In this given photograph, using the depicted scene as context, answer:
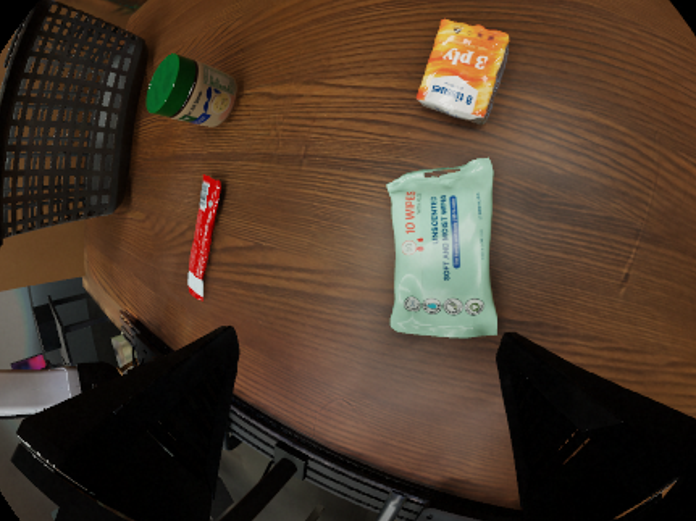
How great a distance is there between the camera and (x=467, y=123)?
0.184 meters

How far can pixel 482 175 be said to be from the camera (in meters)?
0.181

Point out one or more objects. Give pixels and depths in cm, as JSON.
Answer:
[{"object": "orange tissue pack", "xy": [467, 58], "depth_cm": 15.5}, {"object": "wet wipes packet", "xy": [441, 242], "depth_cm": 18.4}, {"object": "red stick packet", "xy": [207, 218], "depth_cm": 29.2}, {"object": "jar", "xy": [218, 104], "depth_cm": 25.1}]

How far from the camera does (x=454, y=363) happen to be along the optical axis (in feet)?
0.686

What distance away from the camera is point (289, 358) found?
0.280 metres

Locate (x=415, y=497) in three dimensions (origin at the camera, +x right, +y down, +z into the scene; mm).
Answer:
(67, 239, 217)

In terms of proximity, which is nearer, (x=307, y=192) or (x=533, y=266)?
(x=533, y=266)

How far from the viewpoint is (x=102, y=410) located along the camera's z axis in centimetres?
3.9

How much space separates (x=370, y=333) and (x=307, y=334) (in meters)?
0.065

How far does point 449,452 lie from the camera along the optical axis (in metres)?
0.218

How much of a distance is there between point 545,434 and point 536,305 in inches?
5.70

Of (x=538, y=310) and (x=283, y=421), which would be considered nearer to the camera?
(x=538, y=310)

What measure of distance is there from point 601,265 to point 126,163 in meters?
0.636

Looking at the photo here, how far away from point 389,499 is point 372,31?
447 mm

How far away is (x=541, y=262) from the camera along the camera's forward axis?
0.173 m

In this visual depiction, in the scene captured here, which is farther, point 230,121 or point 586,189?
point 230,121

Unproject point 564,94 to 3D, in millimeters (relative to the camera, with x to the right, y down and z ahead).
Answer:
(158, -126, 147)

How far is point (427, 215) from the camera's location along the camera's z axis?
189mm
